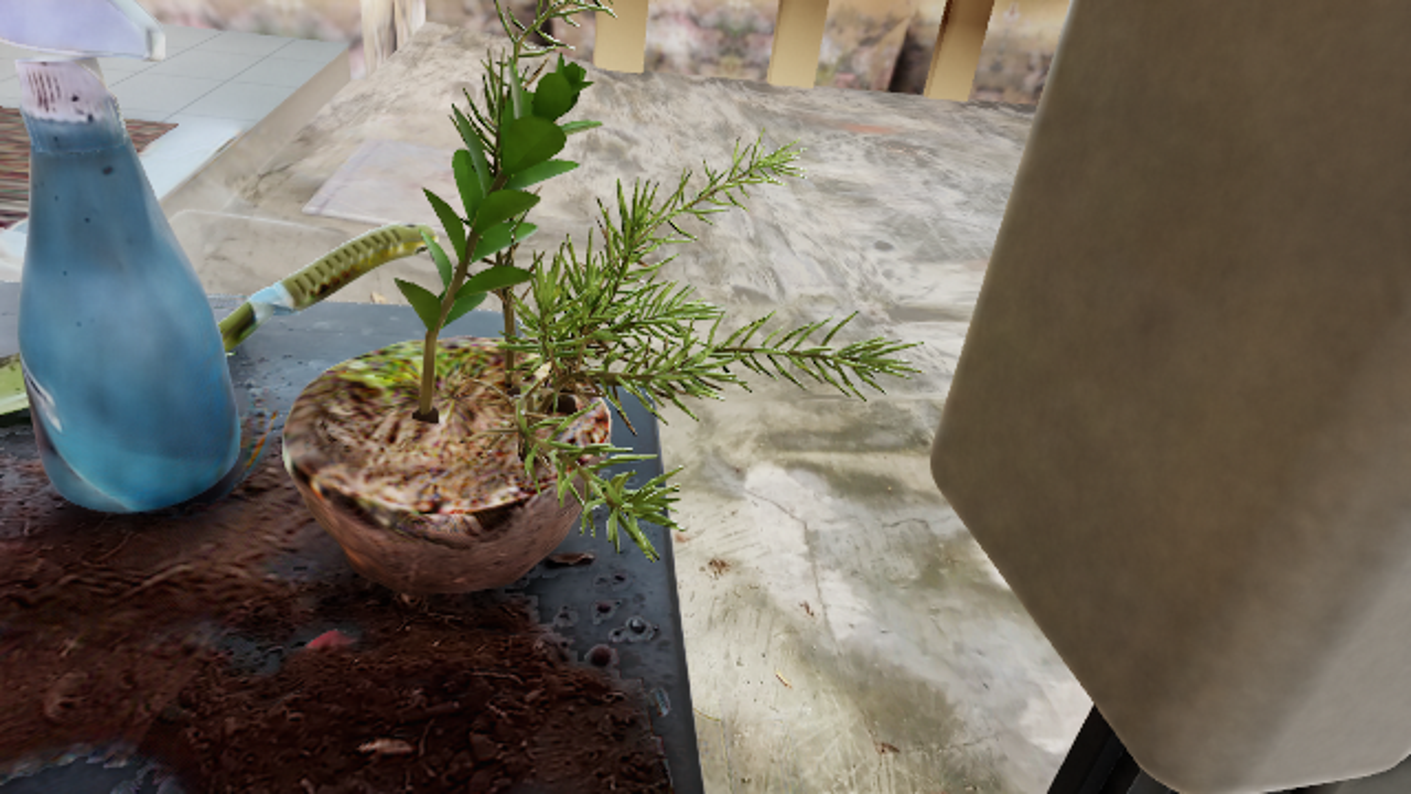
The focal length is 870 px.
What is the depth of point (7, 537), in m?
0.400
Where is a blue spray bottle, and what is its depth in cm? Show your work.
Pixel: (87, 309)
Edges: (80, 152), (154, 509)
Span in pixels = sqrt((154 - 80)**2 + (509 - 152)**2) = 365 px
Real span ~ 16.6 cm
Depth = focal length * real span / span in pixels = 870 * 16.6 / 365 = 39.6 cm
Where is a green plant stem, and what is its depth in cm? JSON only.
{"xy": [651, 501], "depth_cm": 25.2}
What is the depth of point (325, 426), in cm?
36.5
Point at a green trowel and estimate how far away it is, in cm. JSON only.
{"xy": [353, 263], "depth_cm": 57.2}
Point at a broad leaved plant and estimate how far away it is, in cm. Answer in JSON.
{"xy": [490, 208], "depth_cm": 34.6}
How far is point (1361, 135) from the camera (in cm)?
18.1
